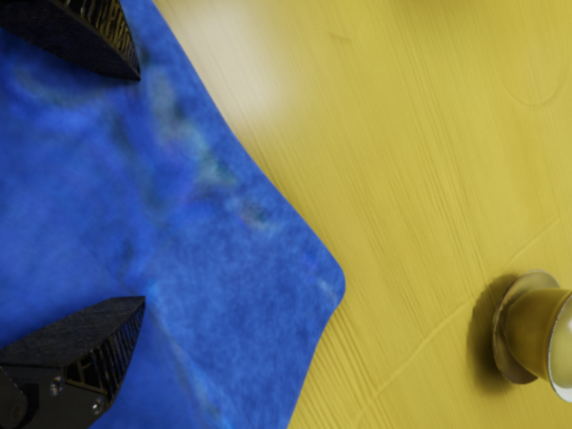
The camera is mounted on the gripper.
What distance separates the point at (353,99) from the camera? Along the camera's viewing axis, the point at (353,99) is 0.27 m out.
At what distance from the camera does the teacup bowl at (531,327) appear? The photo places the teacup bowl at (531,327) at a depth of 0.31 m.
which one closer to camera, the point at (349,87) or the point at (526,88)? Comparing the point at (349,87) and the point at (526,88), the smaller distance from the camera belongs to the point at (349,87).
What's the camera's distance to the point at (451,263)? The distance between the camera and the point at (451,263) comes out to 0.33 m.
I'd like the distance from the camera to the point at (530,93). The distance between the camera and the point at (530,93) comes out to 0.36 m.
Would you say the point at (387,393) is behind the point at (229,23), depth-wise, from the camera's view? yes
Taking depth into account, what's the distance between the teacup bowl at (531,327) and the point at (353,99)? distance from the teacup bowl at (531,327) to the point at (353,99) is roughly 0.22 m
